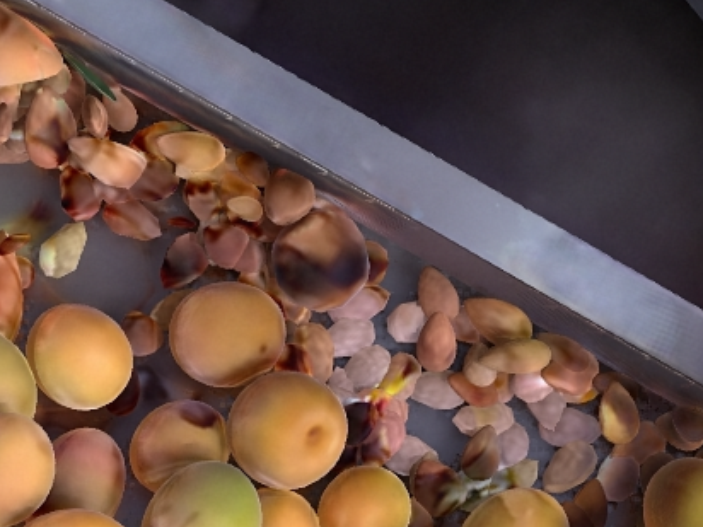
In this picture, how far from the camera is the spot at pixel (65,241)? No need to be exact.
approximately 1.6 m
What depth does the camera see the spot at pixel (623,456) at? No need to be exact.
approximately 1.6 m
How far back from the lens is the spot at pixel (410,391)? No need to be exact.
approximately 1.6 m
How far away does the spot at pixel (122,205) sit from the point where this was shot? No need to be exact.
approximately 1.6 m
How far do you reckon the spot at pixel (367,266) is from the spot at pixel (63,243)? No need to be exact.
approximately 0.1 m
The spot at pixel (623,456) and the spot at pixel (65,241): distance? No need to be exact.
approximately 0.2 m
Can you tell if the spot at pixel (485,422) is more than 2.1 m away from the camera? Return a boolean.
false
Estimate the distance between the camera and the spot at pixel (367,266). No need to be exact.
approximately 1.6 m
